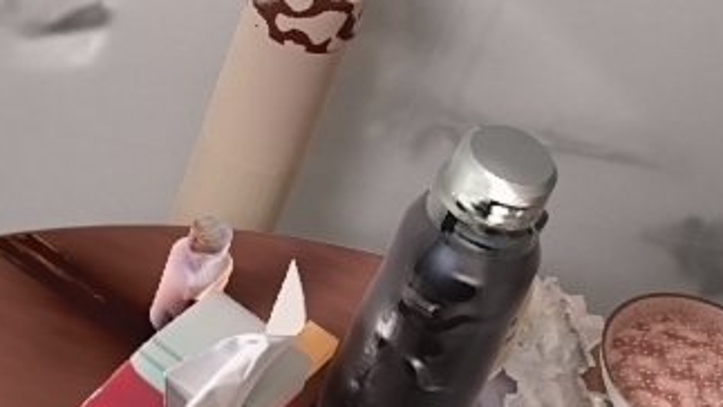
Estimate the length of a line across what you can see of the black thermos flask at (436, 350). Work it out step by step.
True span ≈ 10.8 cm
Opposite edges: (356, 314), (490, 375)
Span in the image = √((490 - 356)² + (375 - 314)²) = 147 px
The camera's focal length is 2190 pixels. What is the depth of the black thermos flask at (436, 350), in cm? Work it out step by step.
Depth = focal length · true span / span in the image = 2190 · 10.8 / 147 = 160.9 cm
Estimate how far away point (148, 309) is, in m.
1.712
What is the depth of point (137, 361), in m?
1.534
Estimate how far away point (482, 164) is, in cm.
149.9
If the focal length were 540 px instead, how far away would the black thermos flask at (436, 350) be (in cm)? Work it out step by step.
Depth = focal length · true span / span in the image = 540 · 10.8 / 147 = 39.7 cm
